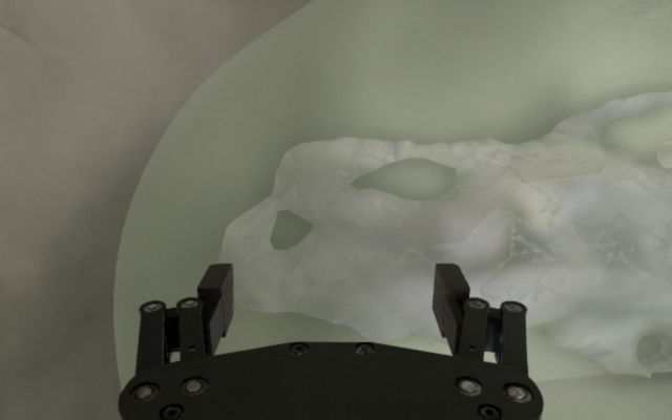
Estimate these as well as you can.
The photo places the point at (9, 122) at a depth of 11.8 cm.
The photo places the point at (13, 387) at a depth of 12.6 cm.
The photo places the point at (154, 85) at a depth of 15.5 cm.
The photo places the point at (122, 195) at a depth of 16.2 cm.
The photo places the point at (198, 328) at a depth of 13.5 cm.
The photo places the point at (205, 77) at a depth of 16.9 cm.
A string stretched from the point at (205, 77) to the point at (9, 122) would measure 6.6 cm.
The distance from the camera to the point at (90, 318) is 15.5 cm.
